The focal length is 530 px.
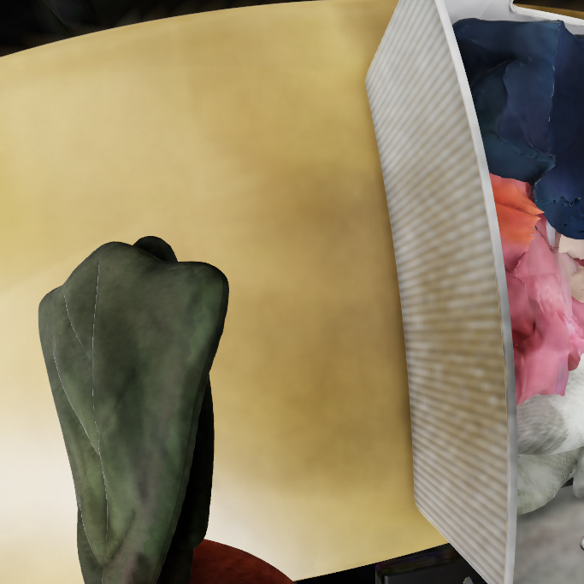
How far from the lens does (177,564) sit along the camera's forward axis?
0.377ft

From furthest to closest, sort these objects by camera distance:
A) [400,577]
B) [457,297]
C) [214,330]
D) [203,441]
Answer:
[400,577] → [457,297] → [203,441] → [214,330]

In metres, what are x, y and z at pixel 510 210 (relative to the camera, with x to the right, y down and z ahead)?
(0.139, -0.053, 0.320)

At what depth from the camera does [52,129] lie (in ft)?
1.214

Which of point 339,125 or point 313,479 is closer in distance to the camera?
point 313,479

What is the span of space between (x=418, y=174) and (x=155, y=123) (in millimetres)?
196

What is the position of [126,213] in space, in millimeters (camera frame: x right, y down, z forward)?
(-118, -59, 373)

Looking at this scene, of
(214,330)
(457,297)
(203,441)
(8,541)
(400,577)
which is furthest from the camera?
(400,577)

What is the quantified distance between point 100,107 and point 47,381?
0.213 m

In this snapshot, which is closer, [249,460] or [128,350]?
[128,350]

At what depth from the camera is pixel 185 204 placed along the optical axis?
38.0 centimetres

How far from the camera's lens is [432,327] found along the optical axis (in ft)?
1.098

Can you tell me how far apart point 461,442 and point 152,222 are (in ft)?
0.839

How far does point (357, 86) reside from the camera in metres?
0.409

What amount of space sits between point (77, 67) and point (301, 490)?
0.371 metres

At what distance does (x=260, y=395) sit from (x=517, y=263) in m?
0.198

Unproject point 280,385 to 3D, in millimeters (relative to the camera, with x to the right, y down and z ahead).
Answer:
(-8, 67, 378)

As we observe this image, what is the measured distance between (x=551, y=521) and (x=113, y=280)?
1.237 feet

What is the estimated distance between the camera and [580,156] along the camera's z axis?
337 millimetres

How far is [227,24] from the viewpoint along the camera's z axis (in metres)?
0.399

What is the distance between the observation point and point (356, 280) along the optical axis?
39.4 cm

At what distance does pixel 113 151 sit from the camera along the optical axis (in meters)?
0.376

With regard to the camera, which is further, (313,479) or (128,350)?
(313,479)
